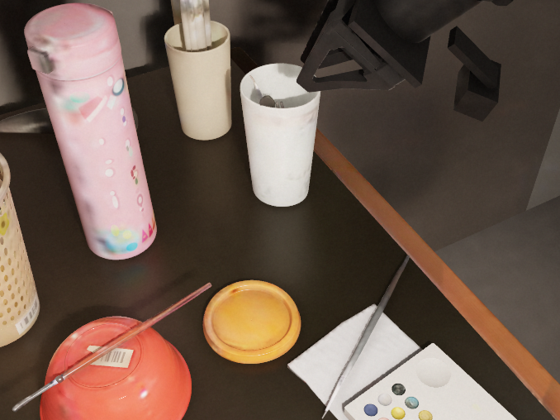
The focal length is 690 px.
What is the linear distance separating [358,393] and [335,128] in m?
0.760

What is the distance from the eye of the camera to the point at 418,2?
0.436 m

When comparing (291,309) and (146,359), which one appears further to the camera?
(291,309)

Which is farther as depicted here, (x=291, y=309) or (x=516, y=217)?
(x=516, y=217)

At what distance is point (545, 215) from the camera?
1.759 metres

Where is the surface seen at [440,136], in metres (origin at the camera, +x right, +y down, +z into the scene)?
(0.326, -0.150, 1.394)

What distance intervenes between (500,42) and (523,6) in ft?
0.246

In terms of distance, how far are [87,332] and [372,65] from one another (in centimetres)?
28.3

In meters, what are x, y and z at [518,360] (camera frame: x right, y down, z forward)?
(0.189, 0.120, 0.546)

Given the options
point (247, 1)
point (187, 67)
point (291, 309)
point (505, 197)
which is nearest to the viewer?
point (291, 309)

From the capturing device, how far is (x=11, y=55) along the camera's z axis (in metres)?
0.861

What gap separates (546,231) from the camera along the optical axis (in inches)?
67.69

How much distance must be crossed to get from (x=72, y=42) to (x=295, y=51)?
0.634 metres

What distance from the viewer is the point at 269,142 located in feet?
2.014

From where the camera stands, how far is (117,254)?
621mm

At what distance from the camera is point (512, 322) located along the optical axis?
4.996ft

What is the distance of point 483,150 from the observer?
1.502m
